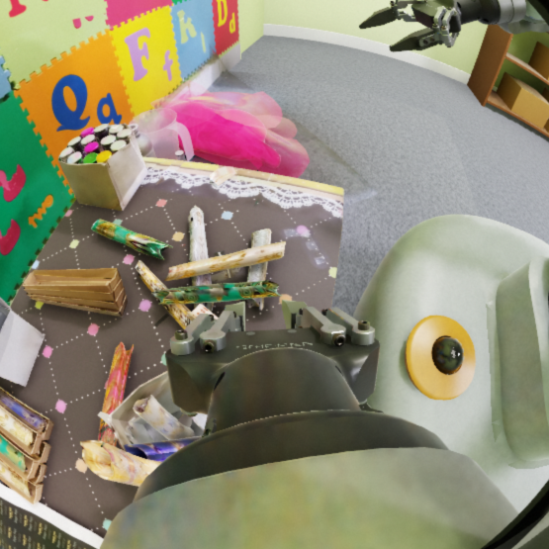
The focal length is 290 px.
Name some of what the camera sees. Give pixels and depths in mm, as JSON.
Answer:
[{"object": "pink tulle", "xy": [217, 126], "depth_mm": 679}, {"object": "green roll", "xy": [165, 295], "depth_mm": 285}, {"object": "white roll", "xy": [194, 225], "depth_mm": 335}]

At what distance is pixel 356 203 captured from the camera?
2.413ft

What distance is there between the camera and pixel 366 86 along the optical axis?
1140 mm

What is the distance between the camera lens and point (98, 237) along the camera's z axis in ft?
1.113

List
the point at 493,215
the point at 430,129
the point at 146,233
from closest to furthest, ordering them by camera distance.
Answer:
the point at 146,233 < the point at 493,215 < the point at 430,129

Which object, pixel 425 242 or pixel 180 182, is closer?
pixel 425 242

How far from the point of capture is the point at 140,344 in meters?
0.276

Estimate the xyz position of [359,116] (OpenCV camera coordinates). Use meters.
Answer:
(0.337, -0.596, 0.976)

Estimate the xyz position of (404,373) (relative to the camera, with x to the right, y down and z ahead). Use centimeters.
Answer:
(13.7, 10.3, 27.6)

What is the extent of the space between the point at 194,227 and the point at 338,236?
17.8cm

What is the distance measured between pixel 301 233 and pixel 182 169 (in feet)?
0.689

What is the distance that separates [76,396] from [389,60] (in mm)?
2121

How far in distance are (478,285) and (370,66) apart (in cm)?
156.5

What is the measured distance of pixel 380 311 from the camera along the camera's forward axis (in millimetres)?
345

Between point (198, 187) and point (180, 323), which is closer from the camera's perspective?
point (180, 323)

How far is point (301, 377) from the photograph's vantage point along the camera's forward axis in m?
0.073

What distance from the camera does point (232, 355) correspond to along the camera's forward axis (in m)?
0.114

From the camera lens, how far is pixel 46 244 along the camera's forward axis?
0.329 metres
